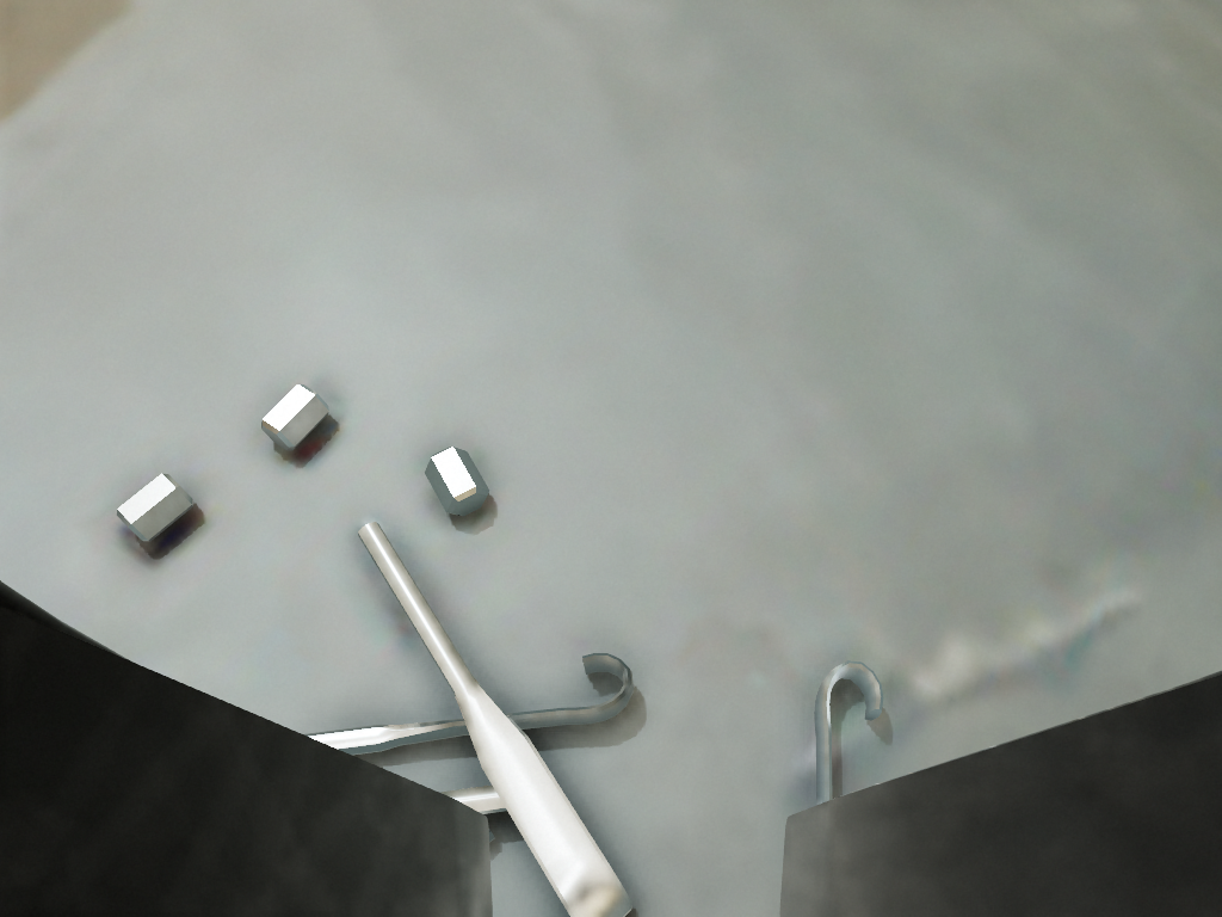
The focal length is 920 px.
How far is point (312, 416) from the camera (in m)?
0.22
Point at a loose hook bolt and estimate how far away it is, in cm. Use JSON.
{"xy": [529, 804], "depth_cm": 17.5}
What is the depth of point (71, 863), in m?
0.02
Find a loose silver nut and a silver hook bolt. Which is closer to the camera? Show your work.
Loose silver nut: at (309, 411), depth ≈ 22.2 cm
Silver hook bolt: at (851, 671), depth ≈ 19.1 cm
Comparison: 19.1 < 22.2
Closer: silver hook bolt
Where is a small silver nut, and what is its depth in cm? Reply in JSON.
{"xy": [150, 512], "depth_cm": 20.8}
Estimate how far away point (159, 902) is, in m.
0.03
